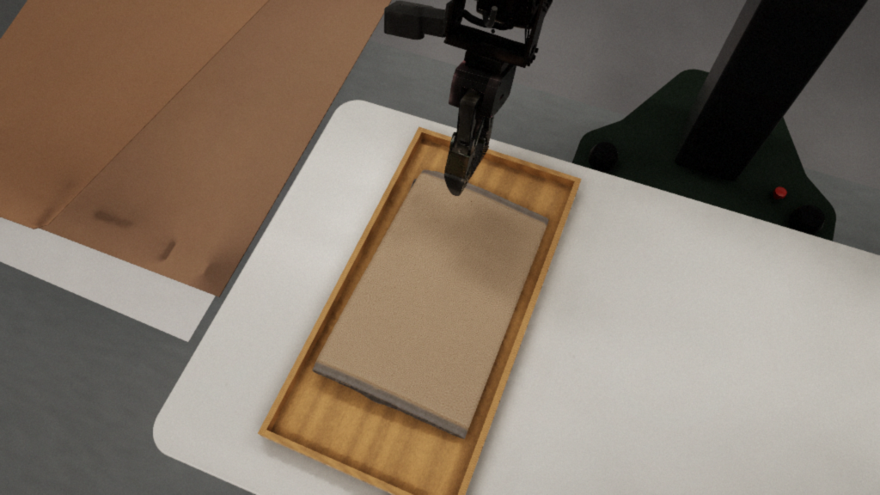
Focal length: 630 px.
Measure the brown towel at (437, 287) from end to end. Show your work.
Real size ~ 33.6 cm
Edges: (387, 406), (480, 187)
Size in pixels = sqrt((480 - 387)**2 + (406 - 187)**2) = 238 px
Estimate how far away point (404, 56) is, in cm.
210.2
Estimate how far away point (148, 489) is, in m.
1.52
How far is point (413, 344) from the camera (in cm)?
81.1
